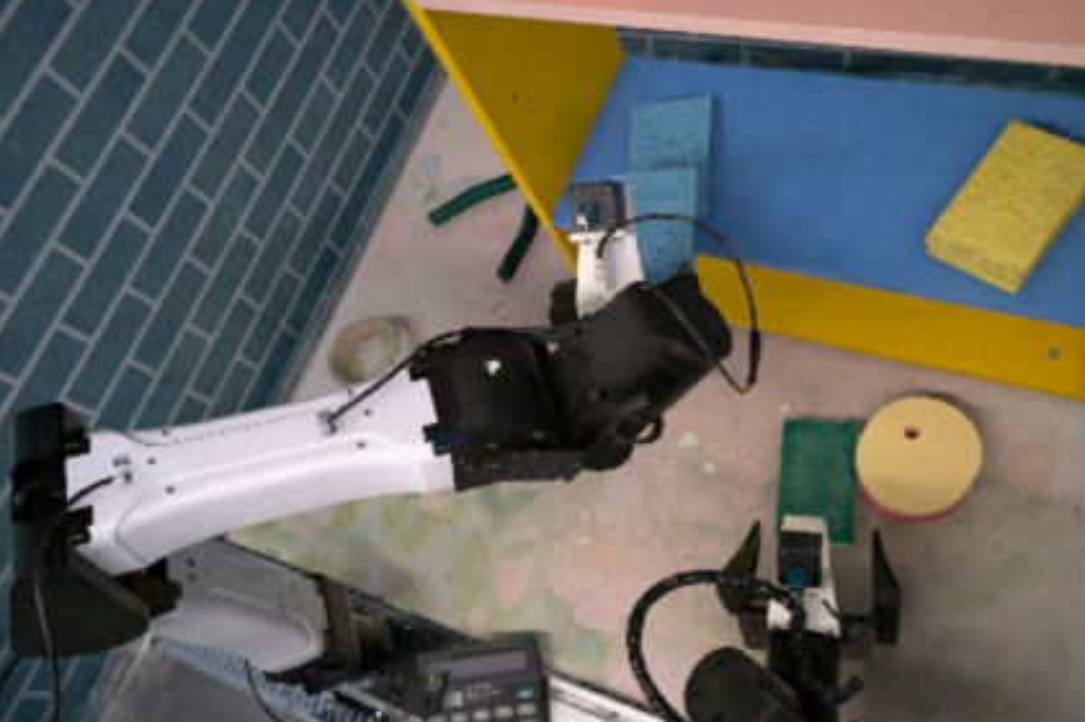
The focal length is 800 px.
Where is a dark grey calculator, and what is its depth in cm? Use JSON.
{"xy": [485, 705], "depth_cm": 74.1}
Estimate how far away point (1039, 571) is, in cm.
67.5
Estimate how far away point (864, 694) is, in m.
0.68
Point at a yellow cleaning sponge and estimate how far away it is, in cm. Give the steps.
Pixel: (1011, 235)
Endpoints: (969, 265), (1061, 136)
Apparent span = √((1061 - 969)² + (265 - 136)²) = 158 px
Real span ≈ 12.5 cm
Distance from the camera = focal length · real span / apparent span = 800 · 12.5 / 158 = 63.3 cm
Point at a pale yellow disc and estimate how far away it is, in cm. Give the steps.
Pixel: (939, 442)
Endpoints: (889, 515), (945, 402)
Apparent span = √((945 - 889)² + (515 - 402)²) = 126 px
Real span ≈ 11.1 cm
Distance from the camera = focal length · real span / apparent span = 800 · 11.1 / 126 = 70.5 cm
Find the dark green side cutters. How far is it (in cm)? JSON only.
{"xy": [460, 207], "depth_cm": 98.0}
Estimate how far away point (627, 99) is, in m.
0.80
